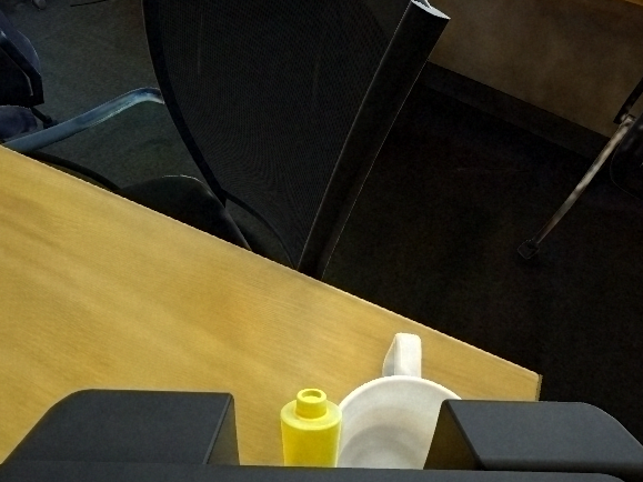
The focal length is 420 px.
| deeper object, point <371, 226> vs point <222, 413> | point <371, 226> |
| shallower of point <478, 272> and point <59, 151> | point <478, 272> |
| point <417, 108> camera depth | 1.67m |
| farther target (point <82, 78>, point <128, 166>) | point <82, 78> |
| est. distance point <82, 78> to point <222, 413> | 2.05m |
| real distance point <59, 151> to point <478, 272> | 1.46m |
